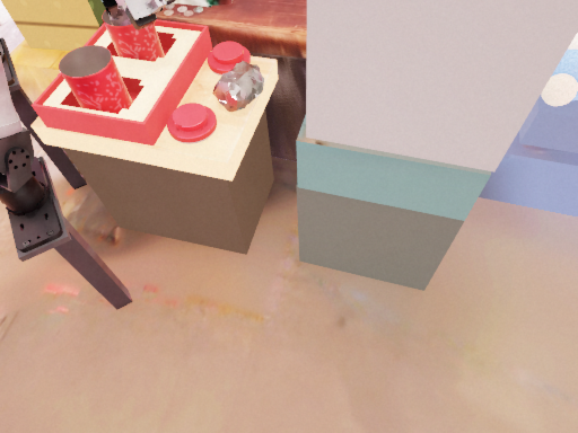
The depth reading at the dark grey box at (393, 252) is 960 millimeters.
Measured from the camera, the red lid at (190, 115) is 793 millimeters away.
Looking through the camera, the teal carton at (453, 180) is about 710 millimeters away.
